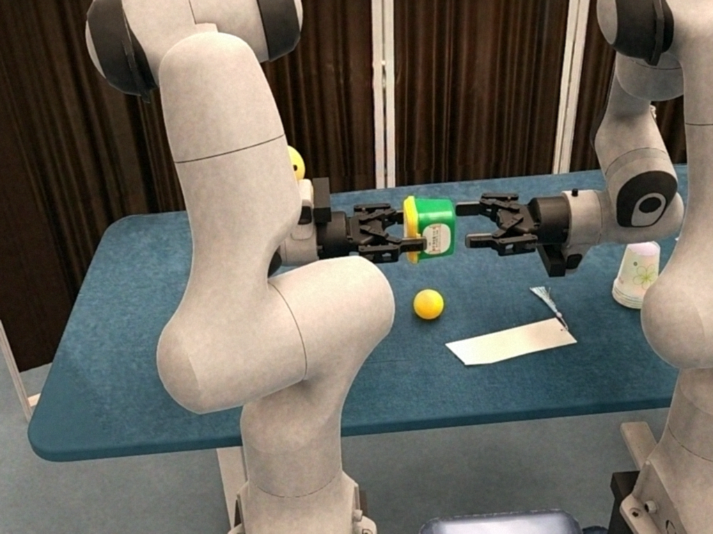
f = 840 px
Query: At what distance from the camera does the white bookmark at pixel (500, 345) appear, in feet? No need to be exact.
Result: Close to 5 ft.
Query: What is the distance between the camera and the yellow ball at pixel (426, 309), in feet? No need to be exact.
Result: Estimated at 5 ft.
Query: Which is the closer of the two, the green lidded container at pixel (434, 213) or pixel (487, 33)?
Result: The nearer one is the green lidded container at pixel (434, 213).
